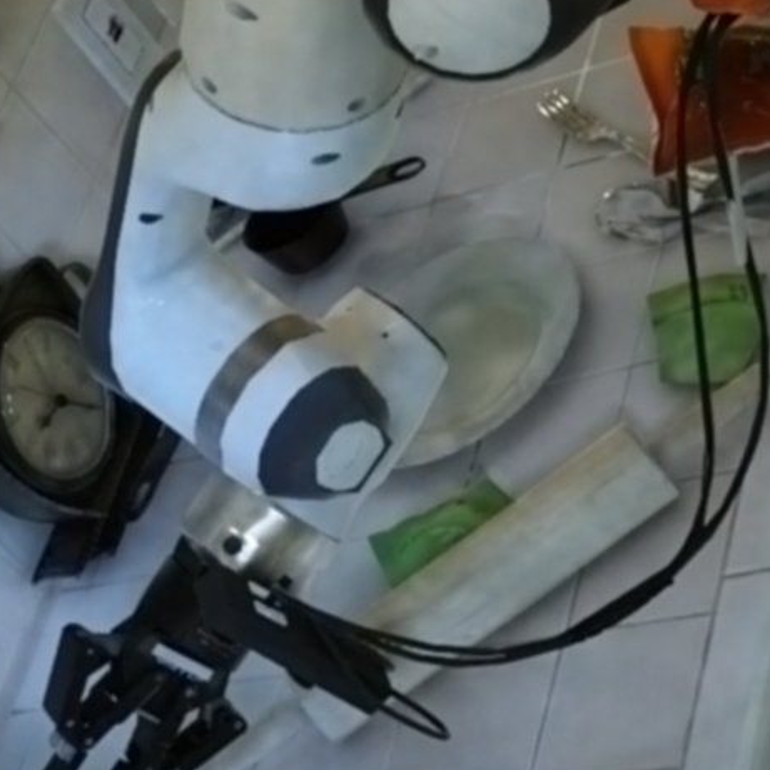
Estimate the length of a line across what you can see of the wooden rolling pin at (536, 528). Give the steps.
Actual span ~ 5.7 cm
Endpoints: (517, 501), (570, 574)
Span in the image = sqrt((570 - 517)**2 + (574 - 501)**2) = 90 px
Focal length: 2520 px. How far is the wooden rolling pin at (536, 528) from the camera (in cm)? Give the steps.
Depth = focal length * actual span / span in the image = 2520 * 5.7 / 90 = 159.6 cm
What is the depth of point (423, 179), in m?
1.997
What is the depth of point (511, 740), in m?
1.553
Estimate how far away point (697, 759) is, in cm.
146.0
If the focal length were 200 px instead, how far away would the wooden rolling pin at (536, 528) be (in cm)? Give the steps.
Depth = focal length * actual span / span in the image = 200 * 5.7 / 90 = 12.7 cm
